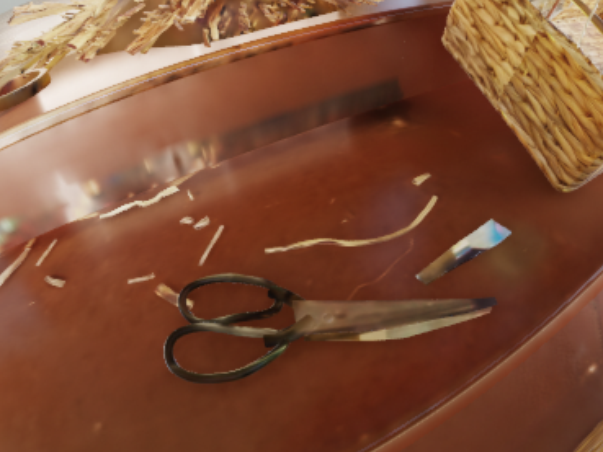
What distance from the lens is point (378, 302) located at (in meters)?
0.300

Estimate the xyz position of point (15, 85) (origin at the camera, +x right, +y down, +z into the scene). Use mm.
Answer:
(-380, -178, 435)

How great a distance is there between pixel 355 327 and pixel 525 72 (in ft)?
0.996

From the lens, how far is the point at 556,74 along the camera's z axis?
322mm

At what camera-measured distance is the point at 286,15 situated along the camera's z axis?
1.449 feet

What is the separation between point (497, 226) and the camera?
354 mm

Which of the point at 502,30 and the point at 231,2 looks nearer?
the point at 502,30

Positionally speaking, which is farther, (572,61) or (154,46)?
(154,46)

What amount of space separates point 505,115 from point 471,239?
167mm

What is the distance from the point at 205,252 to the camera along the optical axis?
1.244ft

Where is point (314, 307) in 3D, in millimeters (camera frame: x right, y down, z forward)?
(9, 60, 301)

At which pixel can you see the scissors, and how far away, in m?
(401, 320), 0.291 m

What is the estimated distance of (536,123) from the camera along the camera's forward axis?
0.371 metres

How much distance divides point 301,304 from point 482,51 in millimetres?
338

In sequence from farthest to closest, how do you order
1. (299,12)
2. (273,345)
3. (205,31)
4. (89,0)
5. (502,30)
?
(89,0) → (299,12) → (205,31) → (502,30) → (273,345)

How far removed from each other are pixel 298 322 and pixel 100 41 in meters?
0.420

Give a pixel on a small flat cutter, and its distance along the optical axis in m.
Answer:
(433, 271), 0.327 m

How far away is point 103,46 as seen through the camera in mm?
468

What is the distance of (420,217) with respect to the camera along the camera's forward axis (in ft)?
1.236
